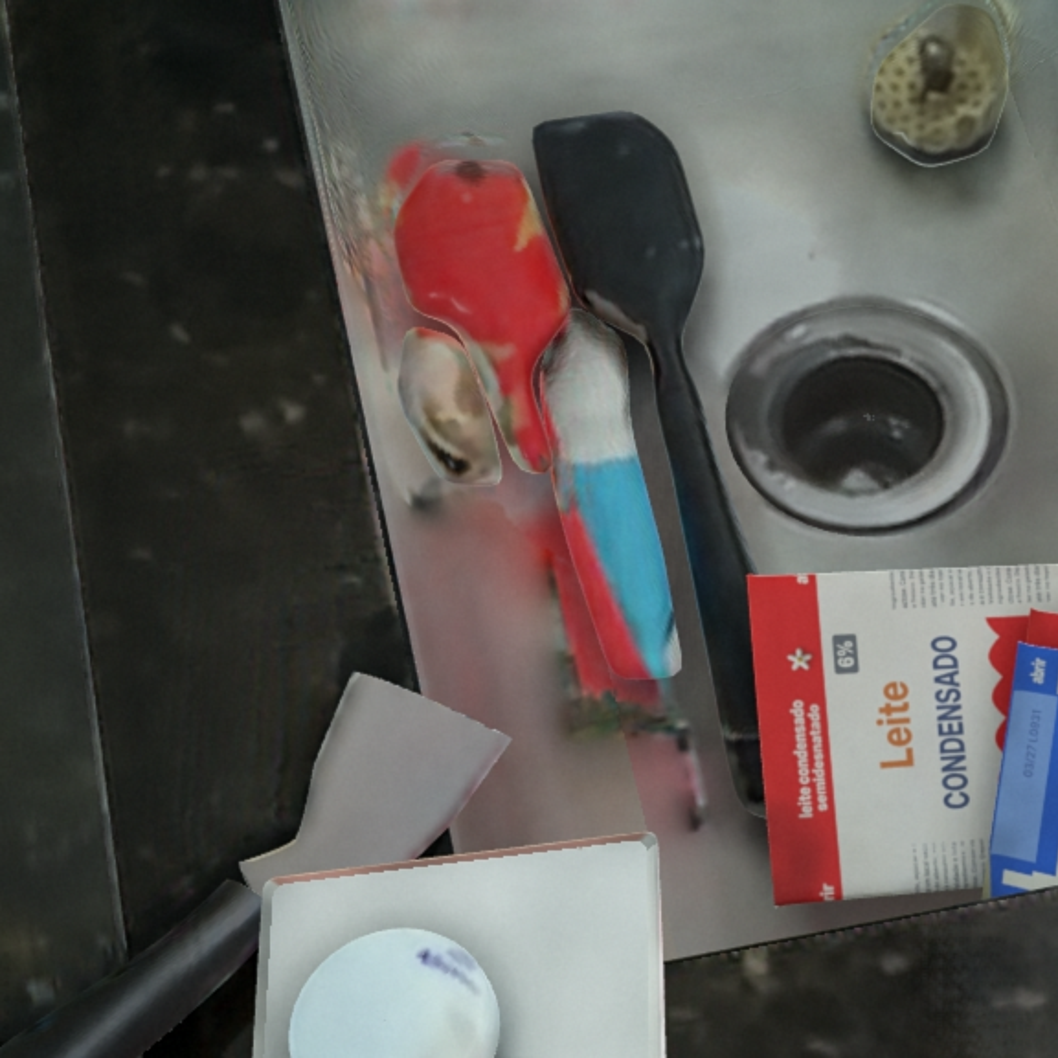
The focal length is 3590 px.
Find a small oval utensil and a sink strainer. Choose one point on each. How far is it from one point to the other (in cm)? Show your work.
Small oval utensil: at (441, 425), depth ≈ 112.5 cm
Sink strainer: at (939, 81), depth ≈ 123.7 cm
Gap in the image plane ≈ 20.4 cm
Depth gap = 123.7 - 112.5 = 11.2 cm
Straight-line distance = √(gap in the image plane² + depth gap²) = √(20.4² + 11.2²) = 23.3 cm
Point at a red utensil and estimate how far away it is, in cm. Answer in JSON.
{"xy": [509, 269], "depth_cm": 118.0}
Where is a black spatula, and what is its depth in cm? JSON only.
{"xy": [601, 215], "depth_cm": 120.2}
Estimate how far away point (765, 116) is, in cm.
126.8
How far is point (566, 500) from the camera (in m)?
1.139
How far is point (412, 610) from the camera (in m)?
1.102
